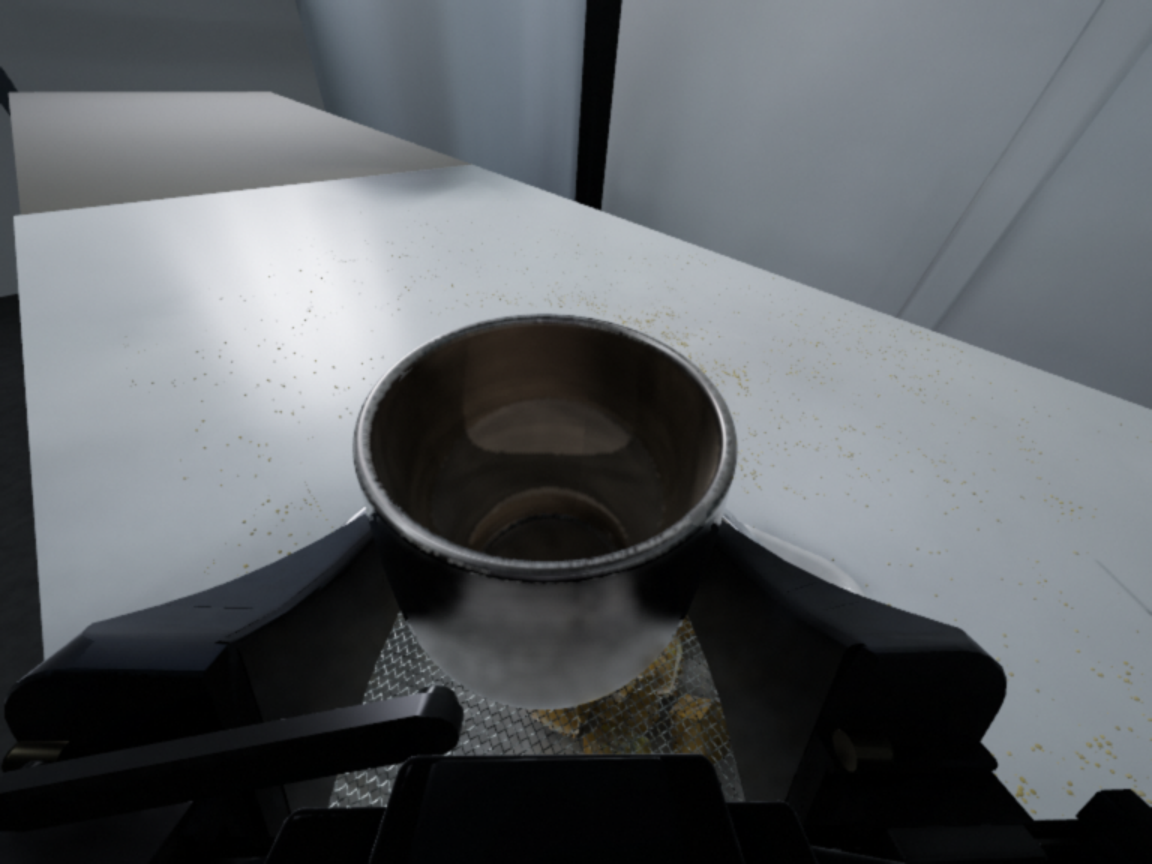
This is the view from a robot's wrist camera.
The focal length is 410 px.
| required jaw opening for the metal cup | 2.4 inches |
